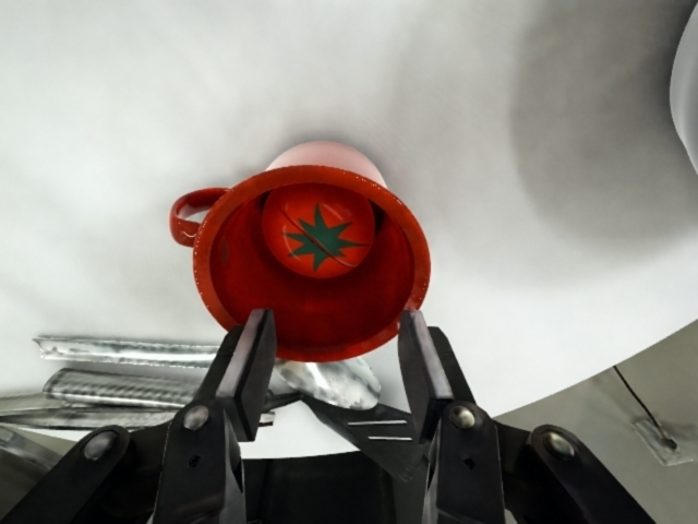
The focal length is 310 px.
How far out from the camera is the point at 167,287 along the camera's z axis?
220 millimetres

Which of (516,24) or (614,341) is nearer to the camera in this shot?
(516,24)

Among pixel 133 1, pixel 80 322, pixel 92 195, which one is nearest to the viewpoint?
pixel 133 1

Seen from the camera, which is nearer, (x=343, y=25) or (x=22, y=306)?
(x=343, y=25)

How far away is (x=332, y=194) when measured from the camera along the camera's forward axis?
5.69 inches

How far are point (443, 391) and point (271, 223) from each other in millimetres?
108

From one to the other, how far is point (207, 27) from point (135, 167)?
0.09m

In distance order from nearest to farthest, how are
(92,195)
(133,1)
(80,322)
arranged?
(133,1)
(92,195)
(80,322)

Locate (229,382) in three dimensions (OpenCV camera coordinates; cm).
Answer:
(-3.2, 3.2, 8.0)

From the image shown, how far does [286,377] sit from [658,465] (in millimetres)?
1111

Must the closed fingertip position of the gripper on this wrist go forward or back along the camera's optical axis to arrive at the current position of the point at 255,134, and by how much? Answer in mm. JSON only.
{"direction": "forward", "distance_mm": 50}

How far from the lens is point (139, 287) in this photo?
0.22 m

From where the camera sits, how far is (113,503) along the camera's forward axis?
0.07m

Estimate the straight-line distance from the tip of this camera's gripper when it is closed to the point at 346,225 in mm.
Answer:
51

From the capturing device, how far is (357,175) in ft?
0.32

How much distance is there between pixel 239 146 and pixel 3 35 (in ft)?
0.37

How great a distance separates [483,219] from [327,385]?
0.588ft

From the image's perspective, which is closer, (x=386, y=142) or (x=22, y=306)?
(x=386, y=142)

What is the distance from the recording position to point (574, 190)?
18.6 cm

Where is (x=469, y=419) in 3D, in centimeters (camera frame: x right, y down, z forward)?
(2.7, 3.6, 7.0)

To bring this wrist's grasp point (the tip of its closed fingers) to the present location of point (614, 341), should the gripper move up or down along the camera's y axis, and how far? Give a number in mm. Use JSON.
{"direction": "down", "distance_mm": 41}

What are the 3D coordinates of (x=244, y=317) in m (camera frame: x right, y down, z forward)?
(-0.047, 0.025, 0.136)

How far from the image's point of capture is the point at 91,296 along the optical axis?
0.22 meters

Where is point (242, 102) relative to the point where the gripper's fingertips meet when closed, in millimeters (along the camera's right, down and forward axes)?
(-51, -106, 41)

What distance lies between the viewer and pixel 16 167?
174 mm

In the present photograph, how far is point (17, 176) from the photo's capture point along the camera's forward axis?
177 millimetres
